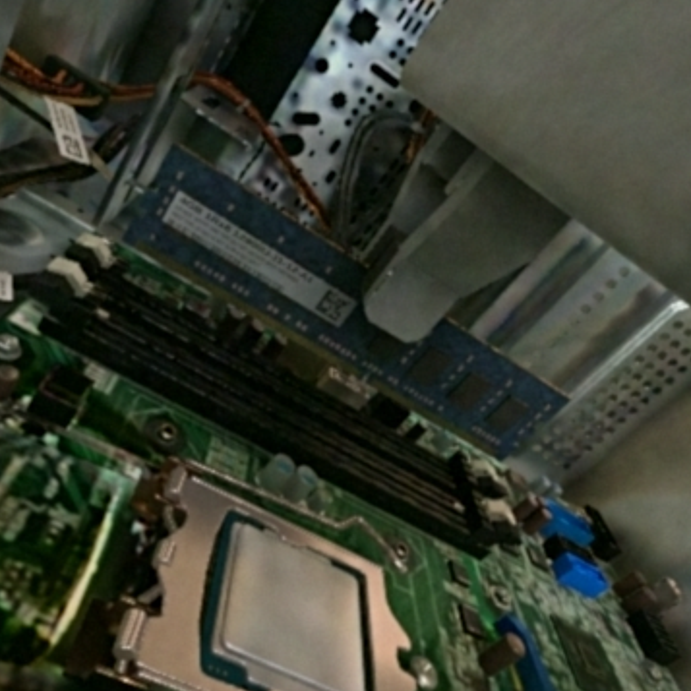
The surface at (107, 599) and the ram at (184, 221): which of them is farther from the lens?
The ram at (184, 221).
How far does the camera sit from the surface at (469, 111)?
Roughly 117 millimetres.
Give me the depth of the surface at (312, 372).
Roughly 206 millimetres.
Give me the range from the camera to the surface at (370, 651).
Roughly 122 millimetres.
